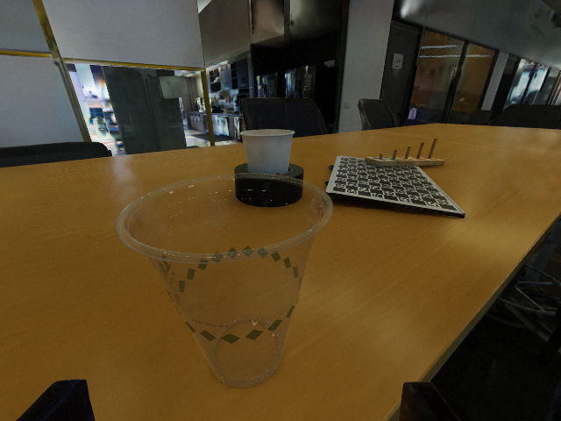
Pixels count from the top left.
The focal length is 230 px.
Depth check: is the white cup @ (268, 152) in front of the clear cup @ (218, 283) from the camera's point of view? nope
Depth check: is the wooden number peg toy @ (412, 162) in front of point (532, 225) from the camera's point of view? nope
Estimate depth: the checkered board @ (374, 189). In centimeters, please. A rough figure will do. 40 cm
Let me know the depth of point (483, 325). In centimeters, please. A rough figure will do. 132 cm
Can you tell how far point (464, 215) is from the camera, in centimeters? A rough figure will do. 33 cm
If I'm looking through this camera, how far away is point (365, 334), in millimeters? 167 mm
